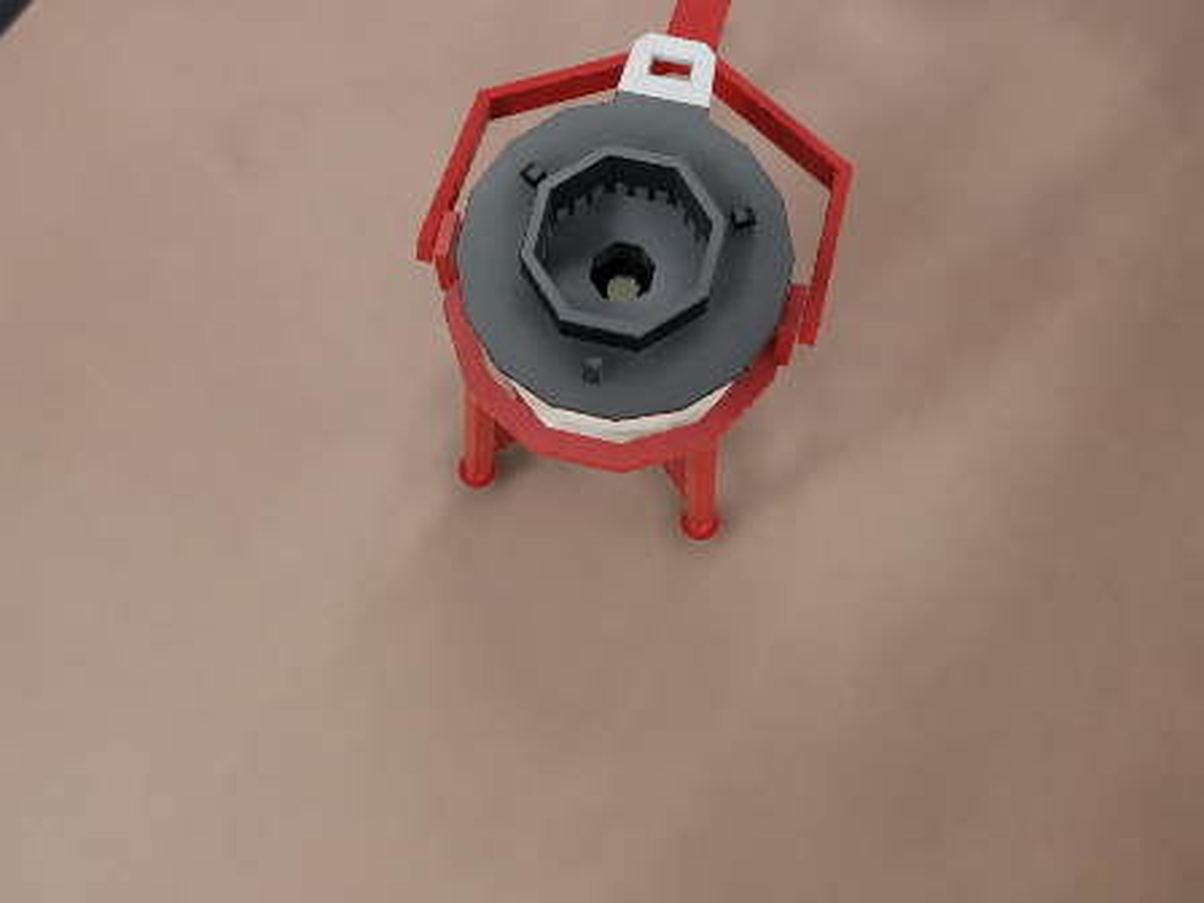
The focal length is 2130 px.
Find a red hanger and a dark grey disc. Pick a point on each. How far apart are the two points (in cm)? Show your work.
Red hanger: at (694, 442), depth ≈ 52.5 cm
Dark grey disc: at (520, 264), depth ≈ 50.9 cm
Difference across the image ≈ 6.1 cm
Depth difference = 52.5 − 50.9 = 1.6 cm
Straight-line distance = √(difference across the image² + depth difference²) = √(6.1² + 1.6²) = 6.3 cm
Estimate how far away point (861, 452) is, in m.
0.607
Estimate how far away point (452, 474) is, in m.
0.620
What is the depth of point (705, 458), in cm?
53.9
